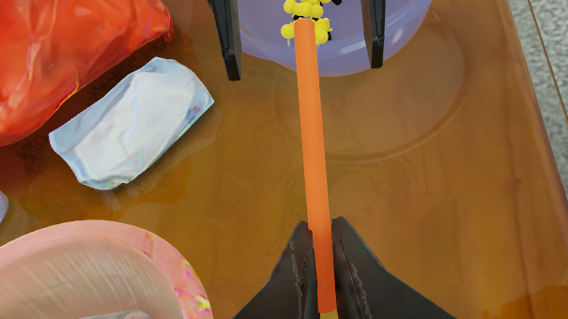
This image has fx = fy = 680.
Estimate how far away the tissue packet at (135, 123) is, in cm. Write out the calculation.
True size ≈ 14.5 cm
Edges: (72, 170), (197, 77)
Size in pixels = √((197 - 72)² + (170 - 77)²) = 156 px
Distance = focal length · true size / size in pixels = 680 · 14.5 / 156 = 63.2 cm
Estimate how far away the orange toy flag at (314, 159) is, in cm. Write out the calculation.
True size ≈ 5.9 cm
Edges: (303, 18), (326, 313)
Size in pixels = √((326 - 303)² + (313 - 18)²) = 296 px
Distance = focal length · true size / size in pixels = 680 · 5.9 / 296 = 13.6 cm
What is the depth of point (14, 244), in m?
0.50
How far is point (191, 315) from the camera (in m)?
0.42
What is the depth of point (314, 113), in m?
0.14
